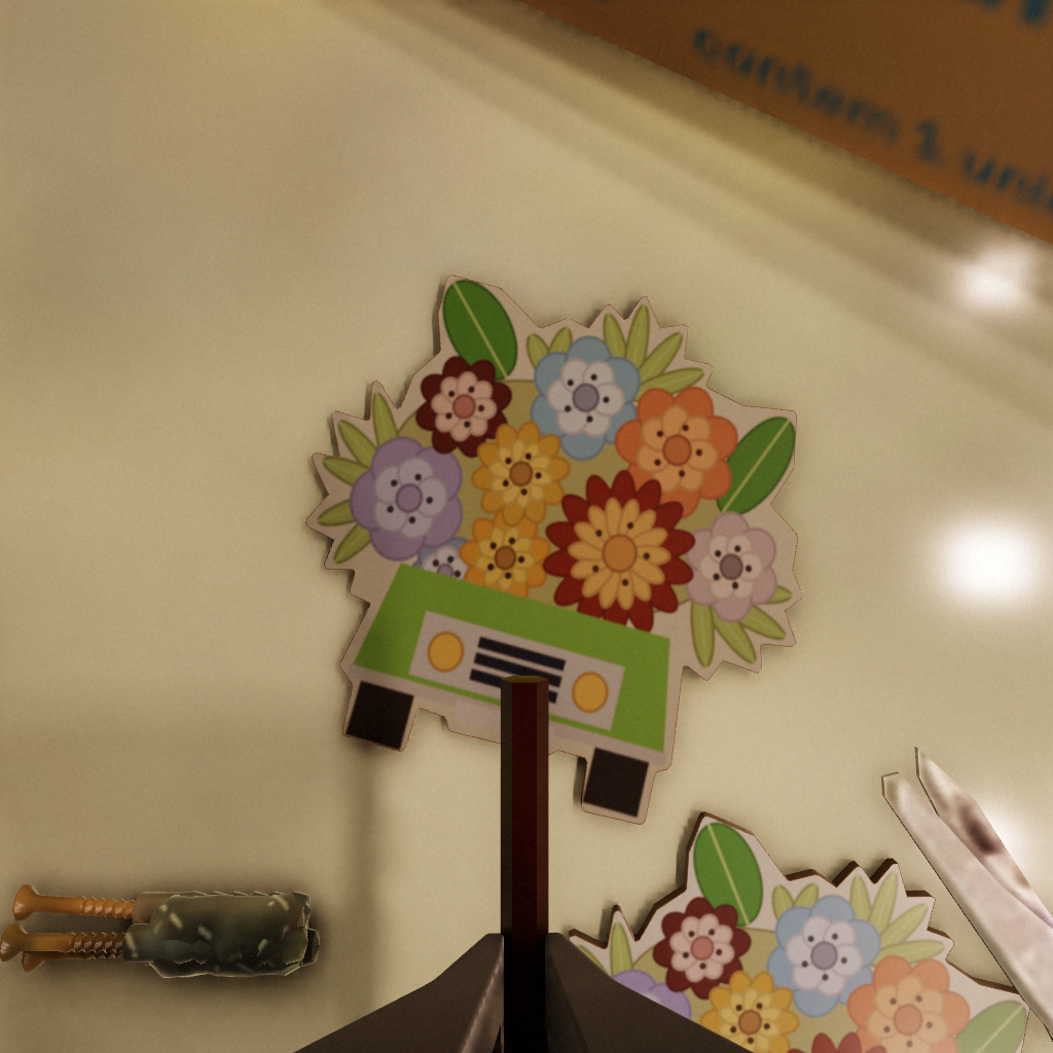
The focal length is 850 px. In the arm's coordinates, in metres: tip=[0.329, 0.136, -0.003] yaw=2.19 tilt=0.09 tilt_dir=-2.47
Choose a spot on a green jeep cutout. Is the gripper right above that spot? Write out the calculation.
Green jeep cutout: pixel (614, 545)
Going straight down, the gripper lands at: (526, 842)
Offset right in the image ≈ 0.020 m
Offset up in the image ≈ 0.067 m
Image right, in the arm's axes = (cos(yaw), sin(yaw)) = (cos(2.19), sin(2.19)) = (-0.580, 0.814)
Image up, in the arm's axes = (-sin(yaw), cos(yaw)) = (-0.814, -0.580)
Move = offset right × image right + offset up × image up = 0.020 × (-0.580, 0.814) + 0.067 × (-0.814, -0.580) = (-0.066, -0.023) m
Goal = tip + move = (0.329, 0.136) + (-0.066, -0.023) = (0.263, 0.113) m
Distance to move = √((-0.066)² + (-0.023)²) = 0.070 m
Lined up (within 0.02 m)? 0.070 ≥ 0.02, so no
